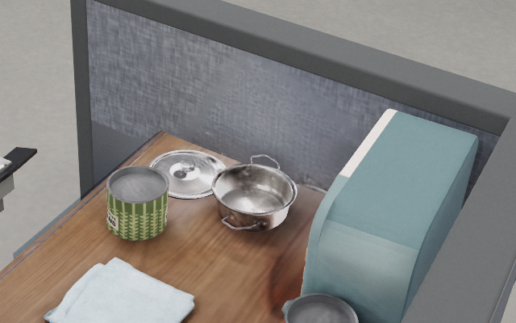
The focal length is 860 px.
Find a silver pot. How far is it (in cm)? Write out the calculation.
Position in the image: (250, 190)
Edge pixels: (217, 212), (291, 178)
Apparent size = √((291 − 217)² + (212 − 178)²) = 81 px
True size ≈ 9.1 cm
Distance = focal length × true size ÷ apparent size = 860 × 9.1 ÷ 81 = 96.6 cm
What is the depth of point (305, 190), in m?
0.992
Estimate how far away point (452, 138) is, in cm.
82.5
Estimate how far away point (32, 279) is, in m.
0.839
